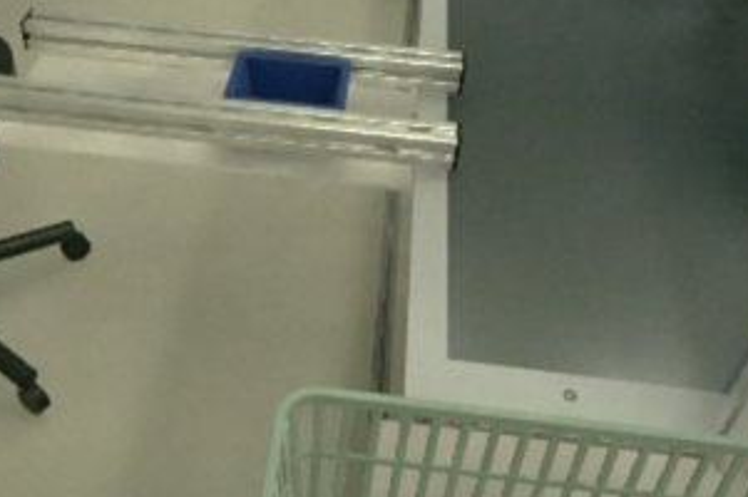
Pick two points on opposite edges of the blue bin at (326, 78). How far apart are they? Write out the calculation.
True size ≈ 11.0 cm
Edges: (228, 74), (347, 86)
Apparent size = √((347 - 228)² + (86 - 74)²) = 120 px
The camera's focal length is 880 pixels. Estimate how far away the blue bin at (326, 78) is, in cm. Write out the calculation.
Distance = focal length × true size / apparent size = 880 × 11.0 / 120 = 80.7 cm
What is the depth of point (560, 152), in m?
0.79
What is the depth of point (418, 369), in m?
0.59
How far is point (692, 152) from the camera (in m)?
0.80
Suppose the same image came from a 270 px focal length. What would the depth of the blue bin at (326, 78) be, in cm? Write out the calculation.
Distance = focal length × true size / apparent size = 270 × 11.0 / 120 = 24.8 cm
